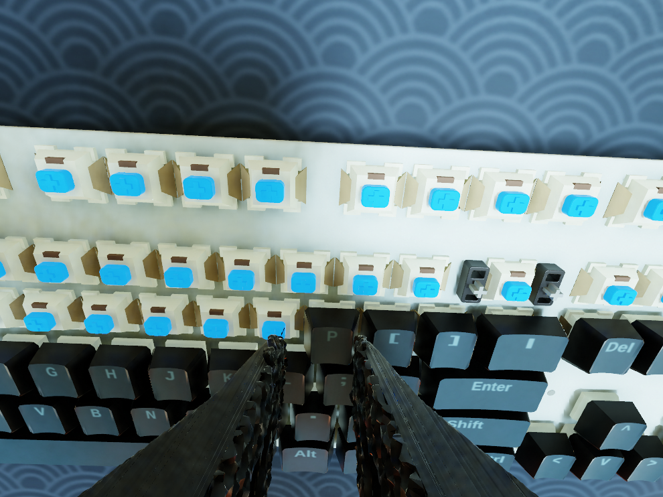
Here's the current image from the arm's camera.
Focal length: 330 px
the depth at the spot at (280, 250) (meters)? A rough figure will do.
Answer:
approximately 0.10m
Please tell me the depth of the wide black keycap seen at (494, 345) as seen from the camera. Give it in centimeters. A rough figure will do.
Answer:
approximately 10cm
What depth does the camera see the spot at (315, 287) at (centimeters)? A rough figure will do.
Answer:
approximately 10cm
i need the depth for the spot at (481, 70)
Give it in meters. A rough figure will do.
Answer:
approximately 0.12m
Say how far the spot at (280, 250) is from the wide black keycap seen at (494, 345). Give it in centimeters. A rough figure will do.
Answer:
approximately 7cm
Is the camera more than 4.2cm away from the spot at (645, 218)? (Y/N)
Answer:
Y
